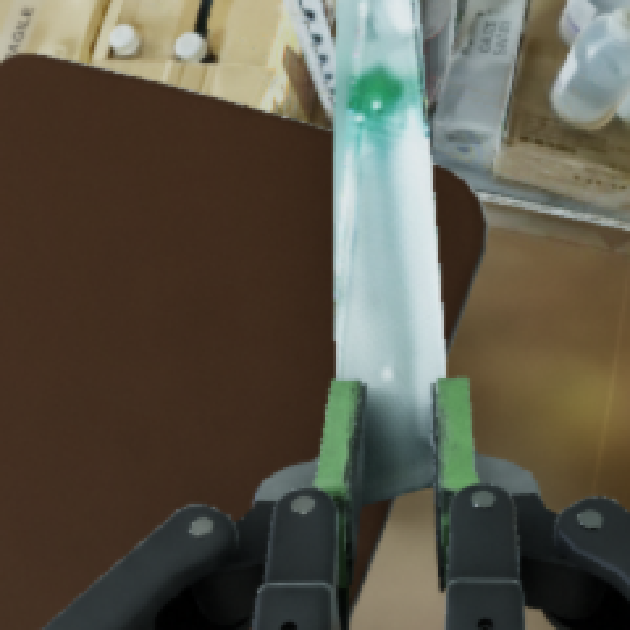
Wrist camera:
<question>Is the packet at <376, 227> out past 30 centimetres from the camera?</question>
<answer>nope</answer>
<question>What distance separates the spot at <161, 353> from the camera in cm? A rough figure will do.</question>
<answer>approximately 24 centimetres</answer>
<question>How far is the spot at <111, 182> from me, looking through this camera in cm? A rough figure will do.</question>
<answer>approximately 25 centimetres</answer>
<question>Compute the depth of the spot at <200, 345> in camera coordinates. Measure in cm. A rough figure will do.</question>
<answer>approximately 24 centimetres</answer>
